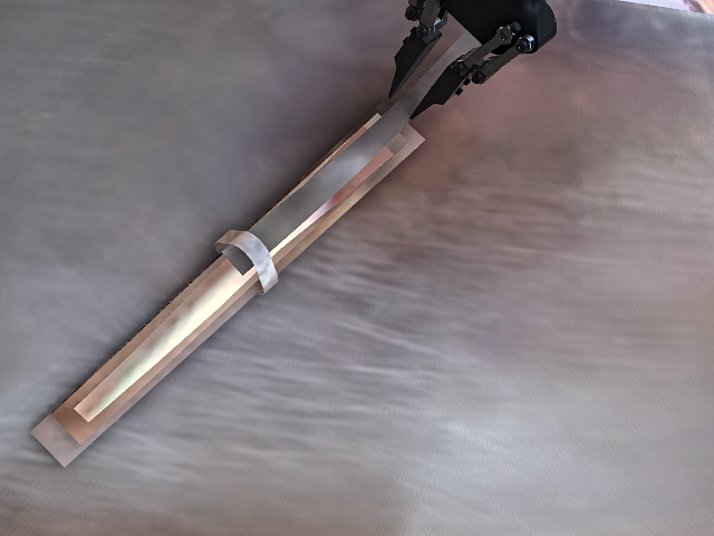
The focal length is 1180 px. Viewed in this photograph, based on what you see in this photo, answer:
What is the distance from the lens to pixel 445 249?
2.604 ft

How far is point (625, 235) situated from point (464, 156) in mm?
126

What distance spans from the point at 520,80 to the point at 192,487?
1.219 ft

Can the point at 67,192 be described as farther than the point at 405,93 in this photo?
No

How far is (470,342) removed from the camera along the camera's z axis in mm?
777

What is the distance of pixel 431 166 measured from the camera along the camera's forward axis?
0.811 meters

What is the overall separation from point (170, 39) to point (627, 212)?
0.340 m

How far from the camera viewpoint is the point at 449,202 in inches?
31.71

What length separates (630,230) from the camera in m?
0.830

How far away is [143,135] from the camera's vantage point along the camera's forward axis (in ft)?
2.533

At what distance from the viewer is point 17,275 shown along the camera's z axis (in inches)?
28.53

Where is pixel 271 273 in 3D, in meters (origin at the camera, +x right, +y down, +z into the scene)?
(-0.053, 0.003, 0.735)

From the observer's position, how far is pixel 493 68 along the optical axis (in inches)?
28.24

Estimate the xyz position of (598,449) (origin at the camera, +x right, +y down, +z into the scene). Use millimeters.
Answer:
(158, 119, 773)

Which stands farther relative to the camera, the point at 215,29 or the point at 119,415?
the point at 215,29

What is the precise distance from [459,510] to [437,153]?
0.244 metres

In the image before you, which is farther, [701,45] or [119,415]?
[701,45]
